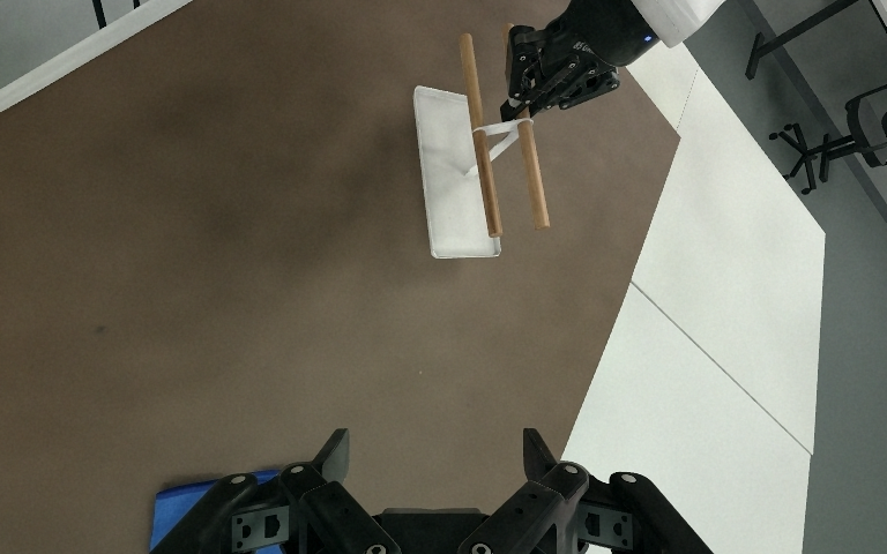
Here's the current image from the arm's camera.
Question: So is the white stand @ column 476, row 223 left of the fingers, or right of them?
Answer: Should be right.

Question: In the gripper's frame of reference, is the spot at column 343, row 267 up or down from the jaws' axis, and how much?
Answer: Just 10.3 centimetres up.

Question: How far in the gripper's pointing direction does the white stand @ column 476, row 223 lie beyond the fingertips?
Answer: Around 29.6 centimetres to go.

